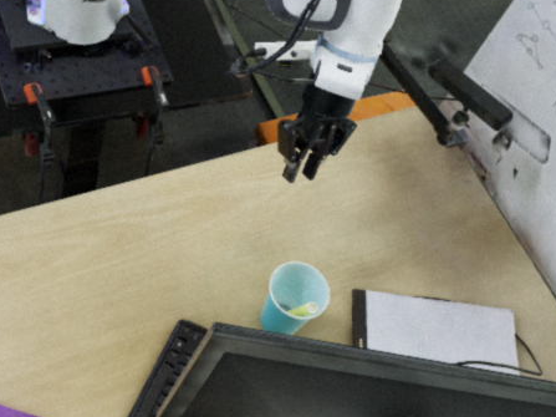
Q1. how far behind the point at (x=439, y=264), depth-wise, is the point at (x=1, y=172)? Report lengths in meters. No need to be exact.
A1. 0.7 m

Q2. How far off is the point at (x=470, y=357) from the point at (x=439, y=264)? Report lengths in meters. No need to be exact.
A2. 0.2 m

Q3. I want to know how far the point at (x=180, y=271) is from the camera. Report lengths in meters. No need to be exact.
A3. 1.5 m

